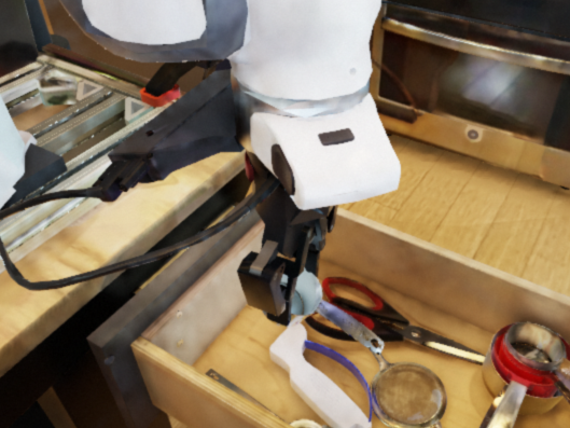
farther of the spot at pixel column 295, row 266 and the measuring cup at column 522, row 344: measuring cup at column 522, row 344
farther of the spot at pixel column 133, row 143 and the spot at pixel column 487, row 77: spot at pixel column 487, row 77
farther of the spot at pixel column 36, row 202 and the spot at pixel column 332, row 397: spot at pixel column 332, row 397
farther of the spot at pixel column 528, row 391 and the spot at pixel column 388, row 336: spot at pixel column 388, row 336
lens-to-small strainer at column 422, row 397 distance (centimeters): 51.2
